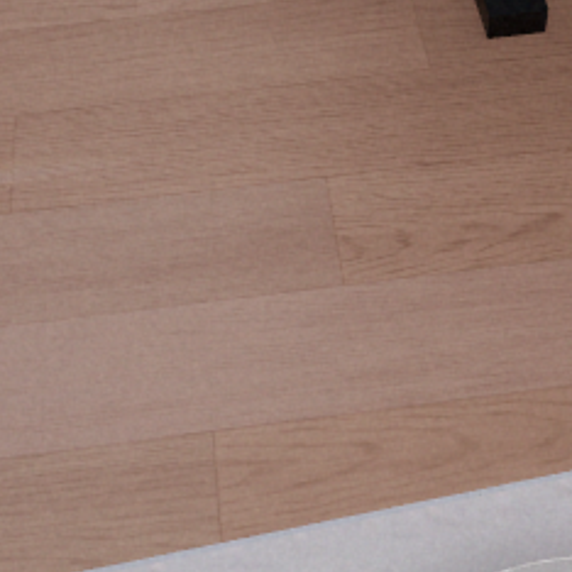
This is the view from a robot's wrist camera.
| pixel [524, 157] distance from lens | 1.26m. |
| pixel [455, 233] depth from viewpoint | 1.20m. |
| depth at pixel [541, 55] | 1.35m. |
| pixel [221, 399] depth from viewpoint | 1.10m. |
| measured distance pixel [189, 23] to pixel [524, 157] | 0.44m. |
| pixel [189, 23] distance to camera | 1.42m. |
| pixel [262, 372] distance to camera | 1.12m. |
